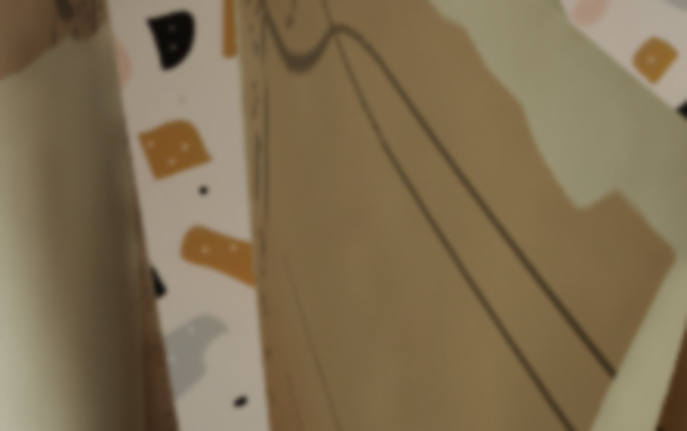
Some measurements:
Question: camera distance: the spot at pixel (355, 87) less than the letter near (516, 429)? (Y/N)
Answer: N

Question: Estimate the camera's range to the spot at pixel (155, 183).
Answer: 69.7 cm or so.

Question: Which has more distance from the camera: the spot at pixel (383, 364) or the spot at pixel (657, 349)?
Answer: The spot at pixel (383, 364).

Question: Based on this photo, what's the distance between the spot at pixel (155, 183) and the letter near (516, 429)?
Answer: I get 63.7 cm.

